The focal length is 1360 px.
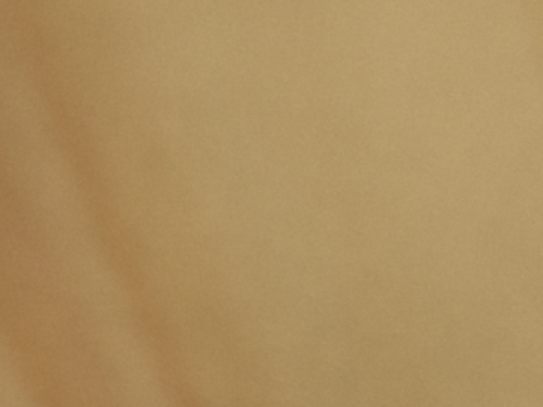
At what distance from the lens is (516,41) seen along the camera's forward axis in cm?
10.4

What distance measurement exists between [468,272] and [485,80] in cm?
1.8

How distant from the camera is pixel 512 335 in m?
0.12

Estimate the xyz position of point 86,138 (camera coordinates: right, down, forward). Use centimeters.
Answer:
(-1.5, -0.5, 10.8)

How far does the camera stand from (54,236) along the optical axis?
4.43 inches

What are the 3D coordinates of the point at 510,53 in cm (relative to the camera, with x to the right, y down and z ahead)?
(1.8, -1.1, 10.4)

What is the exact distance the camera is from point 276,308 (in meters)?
0.12

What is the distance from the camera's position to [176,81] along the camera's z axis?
0.10 metres

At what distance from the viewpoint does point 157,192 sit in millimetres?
110

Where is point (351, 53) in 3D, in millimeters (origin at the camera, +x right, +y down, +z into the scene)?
(6, -11, 104)

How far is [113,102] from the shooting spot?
4.19 inches

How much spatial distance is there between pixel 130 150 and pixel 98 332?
18mm

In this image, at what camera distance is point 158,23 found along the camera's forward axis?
103 mm

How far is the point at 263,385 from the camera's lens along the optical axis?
0.393 ft
